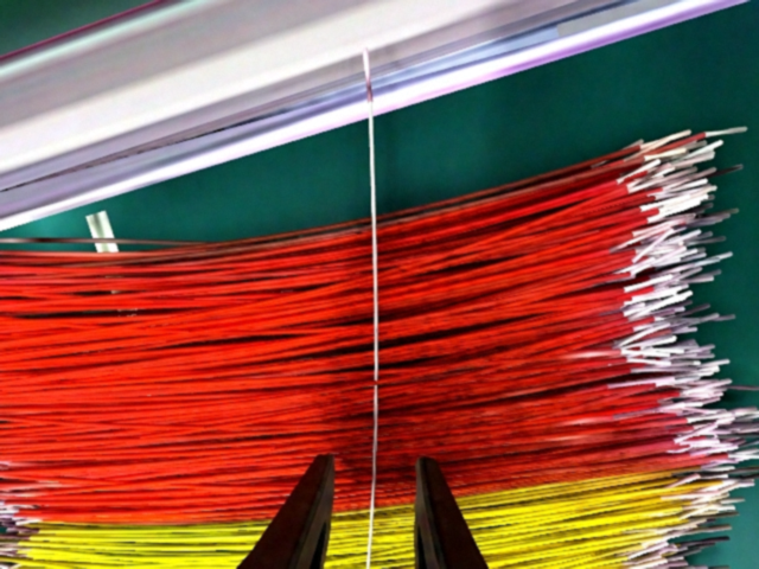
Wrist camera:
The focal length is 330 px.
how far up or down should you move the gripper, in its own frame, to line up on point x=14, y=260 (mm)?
It's 52mm up.
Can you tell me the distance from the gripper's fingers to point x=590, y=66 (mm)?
Distance is 130mm.
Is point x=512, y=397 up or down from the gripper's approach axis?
It's up in the gripper's frame.
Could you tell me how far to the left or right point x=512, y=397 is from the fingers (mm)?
Should be 42mm right.
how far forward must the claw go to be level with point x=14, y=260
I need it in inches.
Looks like 1.1in.
